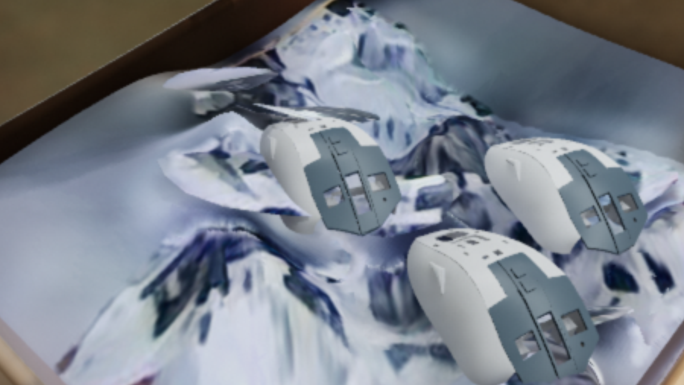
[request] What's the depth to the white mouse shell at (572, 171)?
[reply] Approximately 440 mm.
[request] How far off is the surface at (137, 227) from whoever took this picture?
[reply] It's 416 mm away.
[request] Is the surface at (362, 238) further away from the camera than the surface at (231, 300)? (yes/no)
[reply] yes
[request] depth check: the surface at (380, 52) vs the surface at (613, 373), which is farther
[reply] Farther: the surface at (380, 52)
